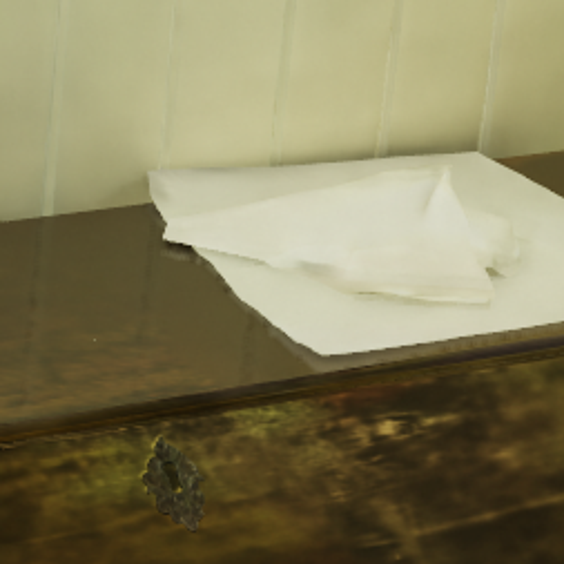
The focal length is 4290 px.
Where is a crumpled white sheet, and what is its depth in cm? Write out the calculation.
Location: (360, 253)
Endpoints: (178, 217), (514, 237)
Apparent span = √((514 - 178)² + (237 - 217)²) = 337 px
Real span ≈ 20.5 cm
Distance from the camera = focal length · real span / apparent span = 4290 · 20.5 / 337 = 261.0 cm
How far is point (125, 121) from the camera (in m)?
2.65
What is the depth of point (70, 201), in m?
2.65
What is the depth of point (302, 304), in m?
2.52
